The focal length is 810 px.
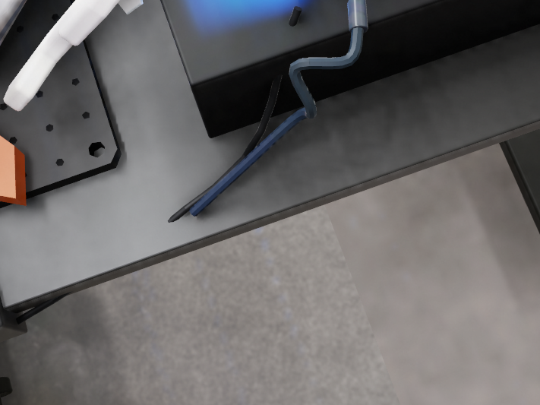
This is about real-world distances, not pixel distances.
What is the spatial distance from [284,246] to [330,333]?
15.4 cm

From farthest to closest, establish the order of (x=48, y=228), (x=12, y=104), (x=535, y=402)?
(x=535, y=402) > (x=48, y=228) > (x=12, y=104)

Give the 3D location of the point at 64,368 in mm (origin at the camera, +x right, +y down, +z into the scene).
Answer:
(-317, 256, 1242)

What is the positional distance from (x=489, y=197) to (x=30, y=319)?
749 millimetres

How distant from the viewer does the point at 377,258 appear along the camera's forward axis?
49.64 inches

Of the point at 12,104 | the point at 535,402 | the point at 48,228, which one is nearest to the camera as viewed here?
the point at 12,104

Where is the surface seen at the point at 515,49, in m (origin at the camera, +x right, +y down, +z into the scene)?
(0.166, -0.104, 0.547)

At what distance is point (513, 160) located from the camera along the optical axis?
1.192 meters

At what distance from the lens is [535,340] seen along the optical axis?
1219 mm

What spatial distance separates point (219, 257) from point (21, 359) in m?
0.344

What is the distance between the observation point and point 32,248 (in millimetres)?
528

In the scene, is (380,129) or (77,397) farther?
(77,397)

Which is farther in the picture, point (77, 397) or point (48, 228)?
point (77, 397)

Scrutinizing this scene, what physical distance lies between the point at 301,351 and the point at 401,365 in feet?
0.498

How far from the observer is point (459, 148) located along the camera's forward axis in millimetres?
532

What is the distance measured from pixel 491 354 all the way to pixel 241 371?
379 mm

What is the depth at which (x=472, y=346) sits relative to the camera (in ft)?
4.005

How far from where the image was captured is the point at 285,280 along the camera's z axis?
125.9 centimetres

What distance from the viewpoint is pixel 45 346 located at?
4.107 feet

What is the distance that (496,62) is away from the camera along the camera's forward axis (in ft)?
1.788

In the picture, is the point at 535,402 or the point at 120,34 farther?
the point at 535,402

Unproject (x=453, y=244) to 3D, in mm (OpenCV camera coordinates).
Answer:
(286, 65, 1261)

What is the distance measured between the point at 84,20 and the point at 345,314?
2.869 ft
